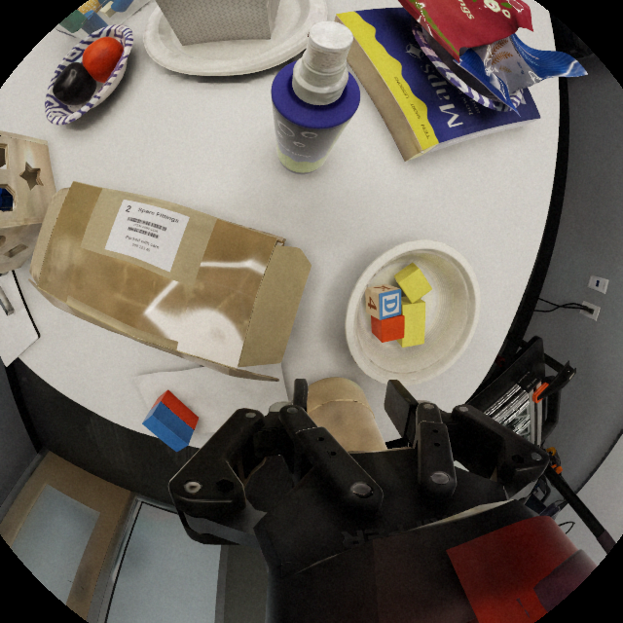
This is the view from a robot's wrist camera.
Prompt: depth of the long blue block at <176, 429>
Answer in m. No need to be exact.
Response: 0.27 meters.

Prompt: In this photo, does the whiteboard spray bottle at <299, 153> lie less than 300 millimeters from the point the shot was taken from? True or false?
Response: True.

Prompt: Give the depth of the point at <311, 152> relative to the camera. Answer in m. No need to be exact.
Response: 0.17 meters.

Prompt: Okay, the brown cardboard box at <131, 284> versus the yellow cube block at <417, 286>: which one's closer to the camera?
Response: The brown cardboard box.

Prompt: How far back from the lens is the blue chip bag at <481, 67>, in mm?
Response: 140 millimeters.

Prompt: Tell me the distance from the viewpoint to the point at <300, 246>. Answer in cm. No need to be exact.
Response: 27 centimeters.

